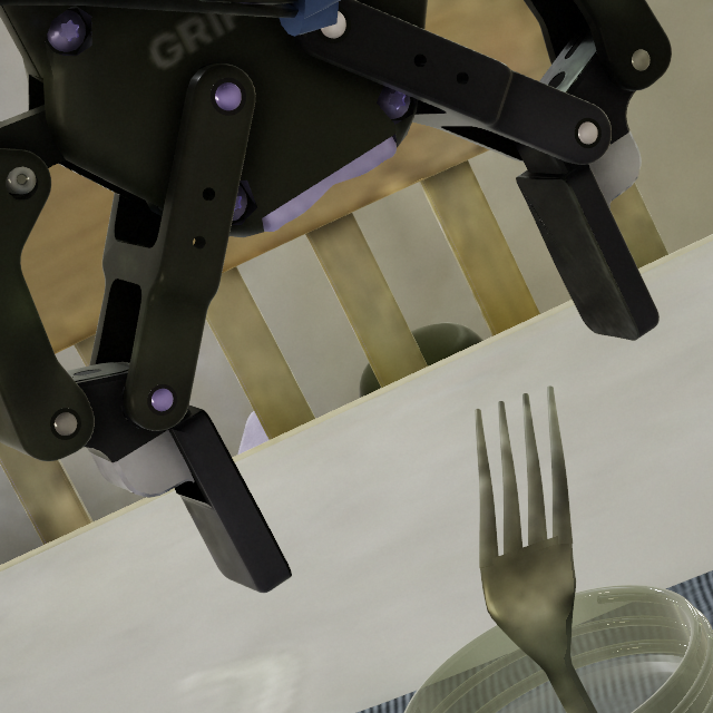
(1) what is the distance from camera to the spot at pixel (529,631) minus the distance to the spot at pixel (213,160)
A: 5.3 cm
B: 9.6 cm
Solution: B
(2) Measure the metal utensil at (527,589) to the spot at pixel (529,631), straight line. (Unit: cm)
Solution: 0.9 cm
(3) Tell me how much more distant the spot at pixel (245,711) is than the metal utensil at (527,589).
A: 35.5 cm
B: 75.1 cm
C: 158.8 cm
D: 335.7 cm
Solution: A
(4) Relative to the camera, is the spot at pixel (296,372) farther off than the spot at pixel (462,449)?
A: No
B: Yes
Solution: B
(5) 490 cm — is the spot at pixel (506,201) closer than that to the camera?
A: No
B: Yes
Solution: B
